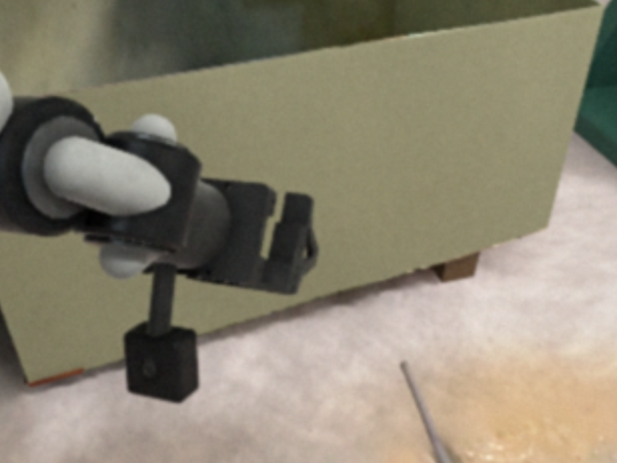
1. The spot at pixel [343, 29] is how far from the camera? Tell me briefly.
Depth: 120.5 centimetres.
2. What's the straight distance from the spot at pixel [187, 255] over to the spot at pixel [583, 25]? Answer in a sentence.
That's roughly 52.6 centimetres.
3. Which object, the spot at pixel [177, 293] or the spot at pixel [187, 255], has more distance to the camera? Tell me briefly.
Probably the spot at pixel [177, 293].
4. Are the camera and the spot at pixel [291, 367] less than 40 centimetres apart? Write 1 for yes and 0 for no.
0
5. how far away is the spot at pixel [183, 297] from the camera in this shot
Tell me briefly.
Around 77.8 centimetres.
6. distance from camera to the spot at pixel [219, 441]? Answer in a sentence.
It's 76.2 centimetres away.
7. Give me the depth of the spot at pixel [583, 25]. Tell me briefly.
Depth: 74.1 centimetres.
